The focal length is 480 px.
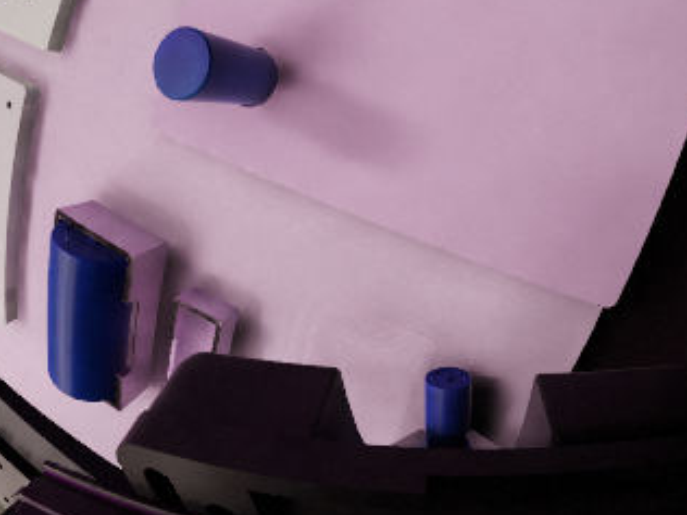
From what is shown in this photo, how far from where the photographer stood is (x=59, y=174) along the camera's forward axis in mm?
173

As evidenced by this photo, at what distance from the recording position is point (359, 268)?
15.0cm

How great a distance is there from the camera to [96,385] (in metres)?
0.16

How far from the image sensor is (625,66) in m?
0.10

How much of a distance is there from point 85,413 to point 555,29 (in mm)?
246

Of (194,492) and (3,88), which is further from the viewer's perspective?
(3,88)

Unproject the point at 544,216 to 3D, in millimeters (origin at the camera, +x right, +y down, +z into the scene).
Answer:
(52, -10, 119)

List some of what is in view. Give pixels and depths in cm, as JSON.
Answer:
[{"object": "thick blue cylinder", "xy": [103, 346], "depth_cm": 15.4}, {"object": "blue peg", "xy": [194, 55], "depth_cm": 9.3}]

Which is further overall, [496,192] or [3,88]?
[3,88]

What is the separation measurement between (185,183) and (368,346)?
0.264ft

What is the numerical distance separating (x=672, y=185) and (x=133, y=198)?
0.600ft

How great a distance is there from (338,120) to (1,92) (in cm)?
15.3

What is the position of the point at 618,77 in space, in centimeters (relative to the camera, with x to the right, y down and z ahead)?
(7.0, -4.6, 10.3)

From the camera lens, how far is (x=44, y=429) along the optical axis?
24.4 centimetres

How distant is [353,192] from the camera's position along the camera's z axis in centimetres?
13.0

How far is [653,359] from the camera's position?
0.14m

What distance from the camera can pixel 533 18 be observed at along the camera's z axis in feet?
0.34
